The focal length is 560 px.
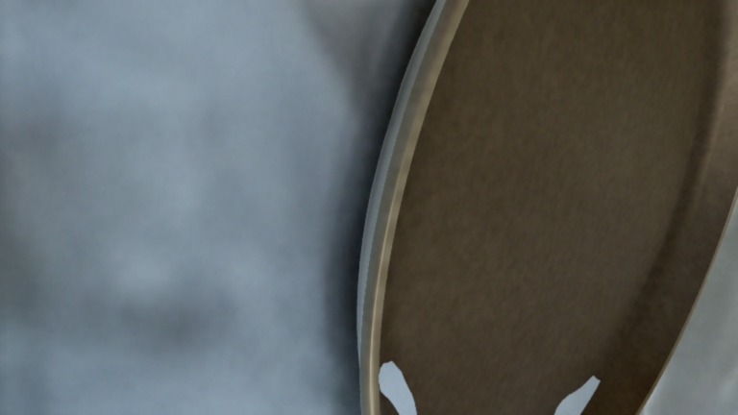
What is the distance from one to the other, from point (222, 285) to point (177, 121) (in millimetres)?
35

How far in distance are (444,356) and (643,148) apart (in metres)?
0.14

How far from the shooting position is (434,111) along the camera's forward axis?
0.458 feet

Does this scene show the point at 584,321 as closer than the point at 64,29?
No

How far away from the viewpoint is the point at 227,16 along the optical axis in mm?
101

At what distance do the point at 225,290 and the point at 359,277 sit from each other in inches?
1.27

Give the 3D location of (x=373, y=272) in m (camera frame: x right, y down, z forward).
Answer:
(0.001, 0.013, 0.110)

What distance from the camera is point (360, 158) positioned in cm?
12.4

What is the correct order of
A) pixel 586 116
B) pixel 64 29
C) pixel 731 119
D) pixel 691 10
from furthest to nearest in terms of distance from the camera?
pixel 731 119
pixel 691 10
pixel 586 116
pixel 64 29

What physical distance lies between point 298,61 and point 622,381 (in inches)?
10.29

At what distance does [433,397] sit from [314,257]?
79mm

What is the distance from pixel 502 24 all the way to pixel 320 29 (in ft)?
0.20

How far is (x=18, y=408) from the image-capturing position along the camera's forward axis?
3.65 inches

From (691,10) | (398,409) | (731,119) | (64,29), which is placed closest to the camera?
(64,29)

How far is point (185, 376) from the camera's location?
111mm

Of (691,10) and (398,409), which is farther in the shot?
(691,10)

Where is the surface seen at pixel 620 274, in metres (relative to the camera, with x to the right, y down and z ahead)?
(0.121, 0.032, 0.267)

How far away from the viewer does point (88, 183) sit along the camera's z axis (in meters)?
0.09

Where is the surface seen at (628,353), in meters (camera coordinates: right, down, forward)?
(0.138, 0.078, 0.295)

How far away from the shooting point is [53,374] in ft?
0.31

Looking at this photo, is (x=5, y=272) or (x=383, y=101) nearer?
(x=5, y=272)

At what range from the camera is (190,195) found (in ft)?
0.35

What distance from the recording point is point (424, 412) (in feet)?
0.58
